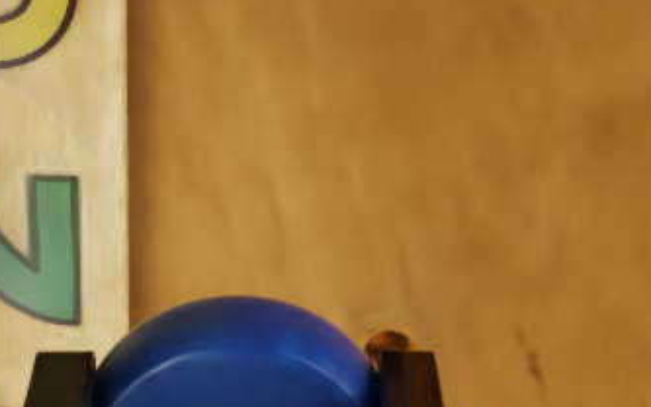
[request] Can you tell how far the spot at 298,331 is from the camera?
[reply] approximately 16.5 cm
[request] What depth would a depth sensor at the camera report for the spot at 460,208?
[reply] approximately 24.2 cm
[request] Would the spot at 433,398 be farther from the viewpoint than the spot at 397,278? (yes/no)
[reply] no
[request] Could you estimate how far the spot at 464,110 is from the camera?
[reply] approximately 23.3 cm
[request] Is the spot at 538,245 at less than 10 cm from the camera? (yes/no)
[reply] no
[request] Tell me the distance between the camera and the spot at 0,206.
[reply] approximately 22.3 cm
[request] Length of the straight line joining the spot at 298,331 and the spot at 464,110?
[reply] approximately 7.9 cm
[request] How distant is the spot at 0,206 from the spot at 538,245?
[reply] approximately 9.1 cm
